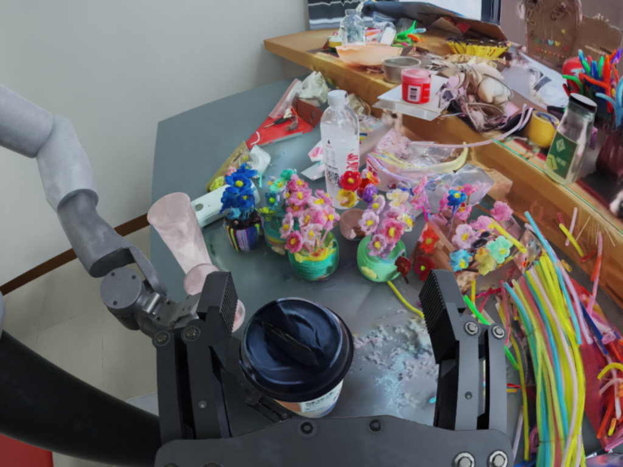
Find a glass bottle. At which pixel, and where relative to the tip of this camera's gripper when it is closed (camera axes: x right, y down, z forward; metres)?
[566,143], offset (0.349, -0.144, 0.196)

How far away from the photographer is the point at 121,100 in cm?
128.1

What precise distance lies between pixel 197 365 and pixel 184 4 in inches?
65.22

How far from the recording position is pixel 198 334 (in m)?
0.08

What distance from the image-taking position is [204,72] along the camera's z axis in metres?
1.39

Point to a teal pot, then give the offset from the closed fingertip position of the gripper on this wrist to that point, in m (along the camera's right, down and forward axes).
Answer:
(310, 242), offset (-0.008, -0.005, 0.309)

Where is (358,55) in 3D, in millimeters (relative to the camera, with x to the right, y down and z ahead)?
(123, -472, 703)

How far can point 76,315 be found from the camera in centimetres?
136.4

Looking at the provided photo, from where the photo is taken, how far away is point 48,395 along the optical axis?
231mm

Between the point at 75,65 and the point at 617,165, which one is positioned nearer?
the point at 617,165

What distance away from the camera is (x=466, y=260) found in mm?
328

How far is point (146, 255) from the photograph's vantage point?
1.63 m

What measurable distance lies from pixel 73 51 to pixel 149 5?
45.0cm

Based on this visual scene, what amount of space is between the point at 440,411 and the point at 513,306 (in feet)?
1.21

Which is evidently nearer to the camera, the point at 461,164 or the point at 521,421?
the point at 521,421

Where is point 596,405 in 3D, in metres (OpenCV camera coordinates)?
(0.344, 0.208, 0.207)

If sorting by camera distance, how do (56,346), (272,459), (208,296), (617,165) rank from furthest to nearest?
(56,346), (617,165), (208,296), (272,459)

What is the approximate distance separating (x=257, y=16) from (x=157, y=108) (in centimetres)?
72.1

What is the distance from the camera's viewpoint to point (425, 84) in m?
0.49

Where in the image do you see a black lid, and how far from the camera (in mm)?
(282,346), 208 mm
